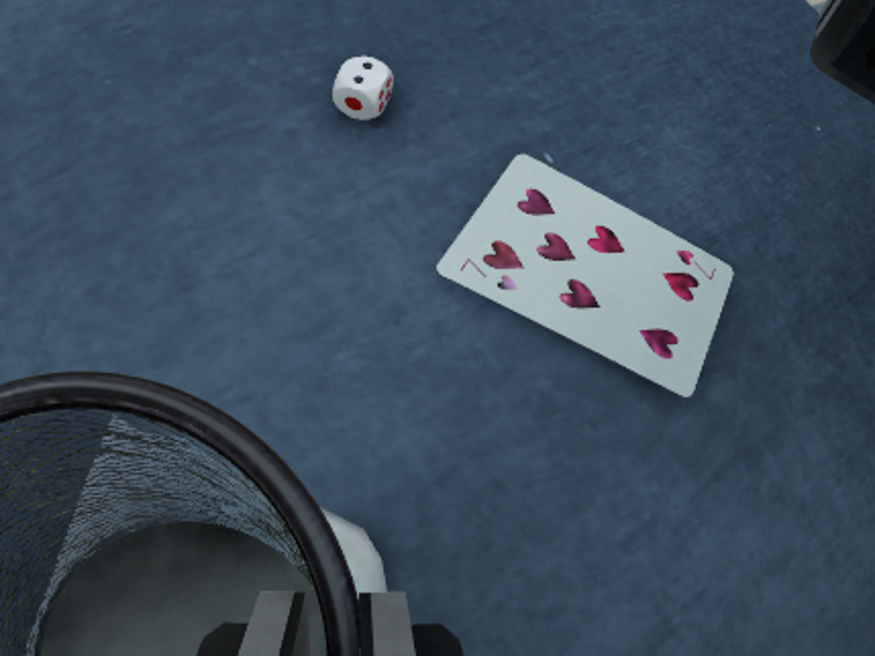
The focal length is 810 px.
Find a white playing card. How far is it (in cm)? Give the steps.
Position in the image: (572, 257)
Edges: (477, 211), (713, 330)
Span in pixels = √((713 - 477)² + (330 - 211)²) = 264 px
True span ≈ 8.7 cm
Depth = focal length · true span / span in pixels = 810 · 8.7 / 264 = 26.7 cm
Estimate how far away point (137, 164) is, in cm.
26.7
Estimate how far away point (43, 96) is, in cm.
27.8
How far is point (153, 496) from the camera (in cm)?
17.7
